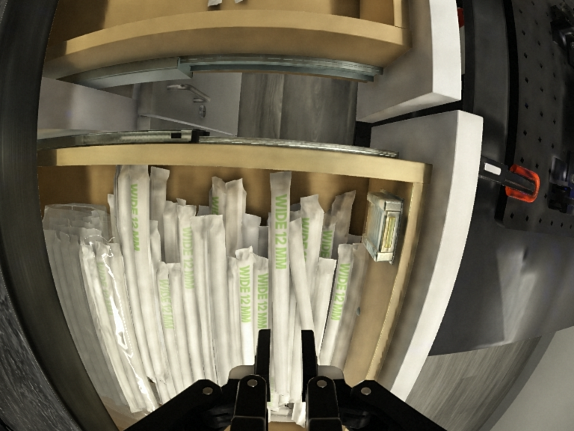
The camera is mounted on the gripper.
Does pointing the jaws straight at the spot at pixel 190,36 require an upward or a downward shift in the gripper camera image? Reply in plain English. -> In my own camera frame, to point at the spot at pixel 190,36 I have to go up.
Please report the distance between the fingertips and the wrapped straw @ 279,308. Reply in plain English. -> The wrapped straw @ 279,308 lies roughly 6.4 cm from the fingertips.
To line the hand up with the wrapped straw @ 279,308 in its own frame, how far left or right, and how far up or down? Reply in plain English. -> To line the gripper up with the wrapped straw @ 279,308 in its own frame, it should move 0.6 cm left and 1.6 cm down.
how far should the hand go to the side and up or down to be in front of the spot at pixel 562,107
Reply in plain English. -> For the TCP to aim directly at the spot at pixel 562,107, the required in-plane correction is 28.3 cm right and 17.6 cm up.
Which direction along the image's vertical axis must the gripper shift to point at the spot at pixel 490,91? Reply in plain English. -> Judging by the wrist camera, the tool tip reaches alignment with the spot at pixel 490,91 by moving up.
